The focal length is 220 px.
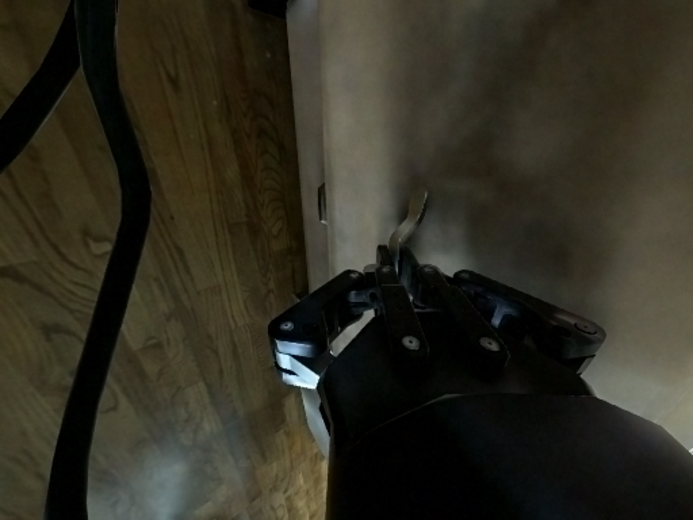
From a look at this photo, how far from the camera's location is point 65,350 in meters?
0.52

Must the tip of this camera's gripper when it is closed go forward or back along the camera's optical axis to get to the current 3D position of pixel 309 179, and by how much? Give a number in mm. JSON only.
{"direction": "forward", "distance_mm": 333}

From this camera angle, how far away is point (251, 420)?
0.92m

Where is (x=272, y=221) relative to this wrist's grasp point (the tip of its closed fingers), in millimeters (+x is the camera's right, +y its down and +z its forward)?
(-265, -118, 528)

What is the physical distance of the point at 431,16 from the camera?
12.3cm

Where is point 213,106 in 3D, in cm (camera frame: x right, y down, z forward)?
(-31.4, -36.2, 52.8)

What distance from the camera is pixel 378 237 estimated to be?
203 mm

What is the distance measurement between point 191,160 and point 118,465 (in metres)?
0.91

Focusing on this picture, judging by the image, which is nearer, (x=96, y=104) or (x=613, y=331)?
(x=96, y=104)

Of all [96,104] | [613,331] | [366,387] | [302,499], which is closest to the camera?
[96,104]

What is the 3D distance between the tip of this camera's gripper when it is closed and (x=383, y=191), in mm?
55

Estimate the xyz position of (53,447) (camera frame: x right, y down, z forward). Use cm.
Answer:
(-73.6, 47.1, 56.3)

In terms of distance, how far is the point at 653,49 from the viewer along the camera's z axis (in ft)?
0.24

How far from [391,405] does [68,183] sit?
2.297 feet

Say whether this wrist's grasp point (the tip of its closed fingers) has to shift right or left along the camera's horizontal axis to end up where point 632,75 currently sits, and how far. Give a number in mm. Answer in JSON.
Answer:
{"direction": "right", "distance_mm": 63}

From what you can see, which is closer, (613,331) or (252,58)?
(613,331)

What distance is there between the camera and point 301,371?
8.4cm

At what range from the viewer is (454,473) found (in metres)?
0.03

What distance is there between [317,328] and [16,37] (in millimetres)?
701

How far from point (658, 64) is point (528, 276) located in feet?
0.28

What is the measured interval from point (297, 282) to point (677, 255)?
31.85 inches

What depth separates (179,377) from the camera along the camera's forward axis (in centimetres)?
68.9

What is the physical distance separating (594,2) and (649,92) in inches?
1.49

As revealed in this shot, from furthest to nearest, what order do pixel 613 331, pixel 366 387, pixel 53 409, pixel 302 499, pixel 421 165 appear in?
pixel 302 499, pixel 53 409, pixel 421 165, pixel 613 331, pixel 366 387

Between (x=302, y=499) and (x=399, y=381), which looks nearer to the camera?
(x=399, y=381)

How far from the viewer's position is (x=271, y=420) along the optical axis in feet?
3.23

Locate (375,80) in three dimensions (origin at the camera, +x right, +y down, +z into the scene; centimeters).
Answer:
(2.1, -13.1, 16.3)
